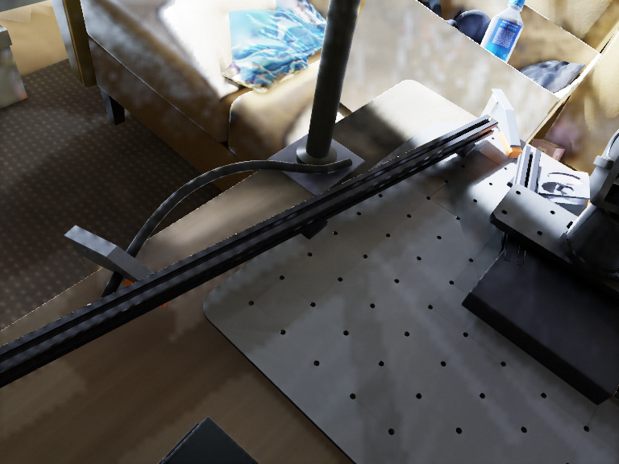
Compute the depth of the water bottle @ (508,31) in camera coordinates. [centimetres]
Roughly 99.3 centimetres.
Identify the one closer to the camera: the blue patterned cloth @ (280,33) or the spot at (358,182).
The spot at (358,182) is closer to the camera.
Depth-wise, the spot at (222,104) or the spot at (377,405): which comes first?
The spot at (377,405), it seems.
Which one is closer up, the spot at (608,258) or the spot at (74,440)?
That would be the spot at (74,440).
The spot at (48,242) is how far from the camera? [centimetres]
Somewhere near 129.4 centimetres.
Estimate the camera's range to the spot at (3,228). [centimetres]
Approximately 130.1 centimetres.
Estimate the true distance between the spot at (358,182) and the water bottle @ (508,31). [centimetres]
Around 69.7 centimetres.
